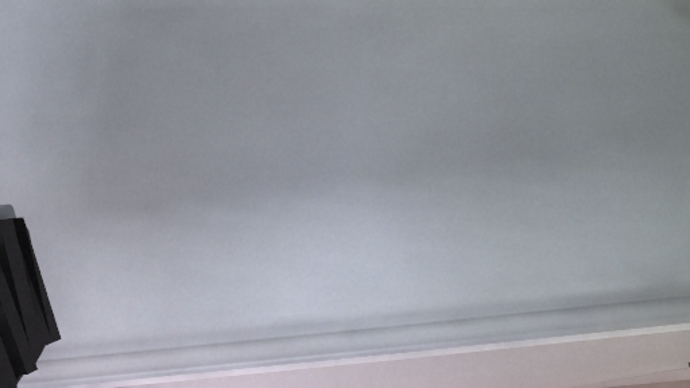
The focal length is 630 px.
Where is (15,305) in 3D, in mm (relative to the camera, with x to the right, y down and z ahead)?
(-43, 14, 81)

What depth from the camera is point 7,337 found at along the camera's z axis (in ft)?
0.257

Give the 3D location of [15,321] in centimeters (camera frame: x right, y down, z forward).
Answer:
(-4.1, 1.6, 7.9)

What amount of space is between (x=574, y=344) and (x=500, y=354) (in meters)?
0.024

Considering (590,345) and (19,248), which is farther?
(590,345)

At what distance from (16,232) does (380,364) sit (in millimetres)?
133

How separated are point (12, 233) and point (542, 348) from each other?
6.31 inches

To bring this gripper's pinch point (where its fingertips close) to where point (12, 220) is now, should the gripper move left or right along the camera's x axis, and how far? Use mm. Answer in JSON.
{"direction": "left", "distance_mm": 48}

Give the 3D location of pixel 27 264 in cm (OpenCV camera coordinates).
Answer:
(-4.3, 0.9, 8.4)

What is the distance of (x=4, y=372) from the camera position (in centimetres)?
7.7

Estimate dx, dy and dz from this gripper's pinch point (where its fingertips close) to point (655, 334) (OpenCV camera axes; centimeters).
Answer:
(8.6, 3.5, 10.2)

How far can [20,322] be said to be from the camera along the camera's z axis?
0.080 meters

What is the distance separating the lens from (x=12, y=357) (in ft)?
0.260

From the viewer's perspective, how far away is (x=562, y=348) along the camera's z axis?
0.661 feet

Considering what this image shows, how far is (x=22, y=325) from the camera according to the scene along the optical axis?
3.24 inches

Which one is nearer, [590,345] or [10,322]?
[10,322]

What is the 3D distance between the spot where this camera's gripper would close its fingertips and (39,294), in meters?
0.048

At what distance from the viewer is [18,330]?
0.260 feet

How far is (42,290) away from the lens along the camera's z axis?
0.282 ft

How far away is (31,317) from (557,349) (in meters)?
0.167

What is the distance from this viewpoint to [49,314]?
0.088 m

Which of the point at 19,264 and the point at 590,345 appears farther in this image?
the point at 590,345

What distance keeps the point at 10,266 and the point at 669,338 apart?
0.646 ft
